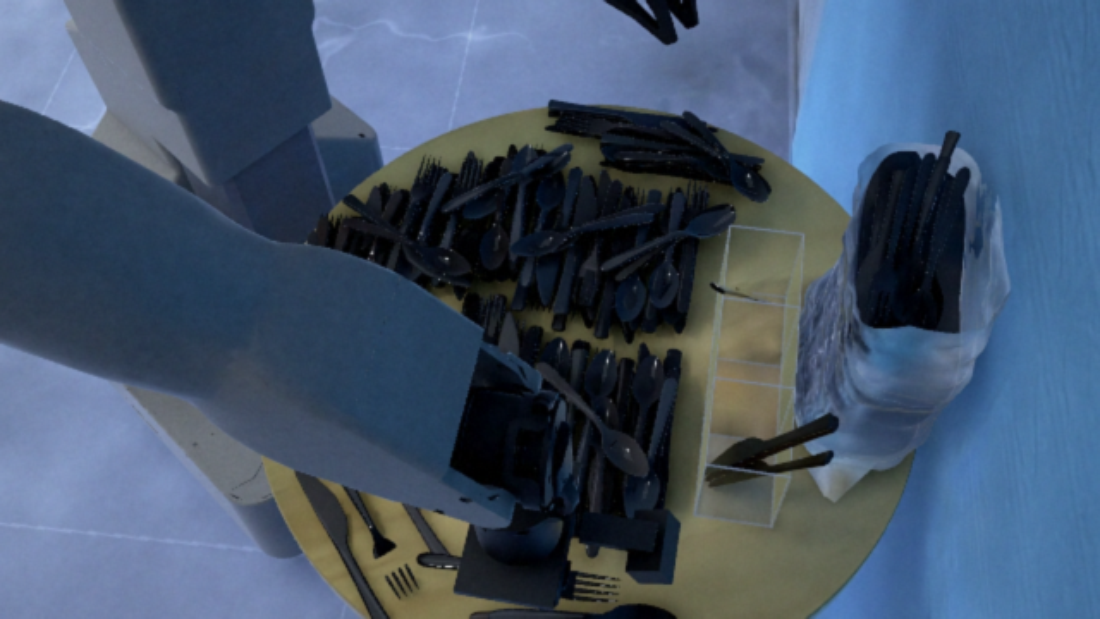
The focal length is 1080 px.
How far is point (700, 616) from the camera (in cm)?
83.7
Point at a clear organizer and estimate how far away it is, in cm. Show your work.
Position in the image: (757, 341)
Opposite edges: (739, 522), (770, 230)
Span in pixels = √((770 - 739)² + (522 - 230)²) = 294 px
Actual span ≈ 25.0 cm
Depth = focal length × actual span / span in pixels = 1080 × 25.0 / 294 = 91.8 cm
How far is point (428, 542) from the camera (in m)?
0.871
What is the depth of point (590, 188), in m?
1.052
